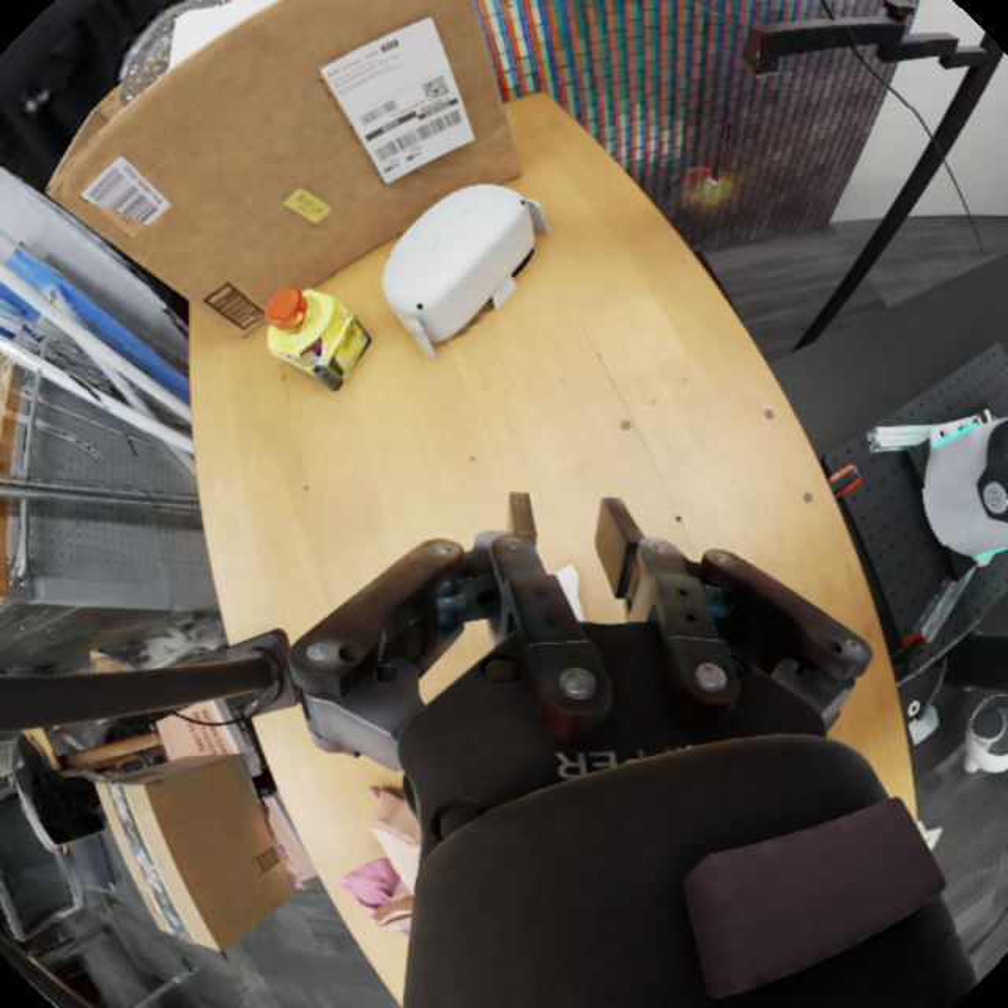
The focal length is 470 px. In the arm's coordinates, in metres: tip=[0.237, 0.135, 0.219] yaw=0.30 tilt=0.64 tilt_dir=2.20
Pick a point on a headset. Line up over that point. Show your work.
Headset: pixel (449, 237)
Spot straight below the gripper: (577, 555)
Offset right in the picture ~ -0.105 m
Offset up in the picture ~ 0.261 m
Picture right, in the arm's axes = (cos(yaw), sin(yaw)) = (cos(0.30), sin(0.30)) = (0.955, 0.296)
Picture up, in the arm's axes = (-sin(yaw), cos(yaw)) = (-0.296, 0.955)
Move = offset right * picture right + offset up * picture up = -0.105 * (0.955, 0.296) + 0.261 * (-0.296, 0.955) = (-0.178, 0.218) m
Target = tip + move = (0.237, 0.135) + (-0.178, 0.218) = (0.059, 0.353) m
Length of the move = sqrt((-0.178)**2 + 0.218**2) = 0.281 m
Lined up already (within 0.02 m)? 0.281 >= 0.02, so no
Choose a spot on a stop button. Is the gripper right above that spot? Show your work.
Stop button: pixel (322, 336)
Spot straight below the gripper: (577, 555)
Offset right in the picture ~ -0.219 m
Offset up in the picture ~ 0.178 m
Picture right, in the arm's axes = (cos(yaw), sin(yaw)) = (cos(0.30), sin(0.30)) = (0.955, 0.296)
Picture up, in the arm's axes = (-sin(yaw), cos(yaw)) = (-0.296, 0.955)
Move = offset right * picture right + offset up * picture up = -0.219 * (0.955, 0.296) + 0.178 * (-0.296, 0.955) = (-0.262, 0.105) m
Target = tip + move = (0.237, 0.135) + (-0.262, 0.105) = (-0.025, 0.240) m
Length of the move = sqrt((-0.262)**2 + 0.105**2) = 0.282 m
Lined up (within 0.02 m)? 0.282 >= 0.02, so no
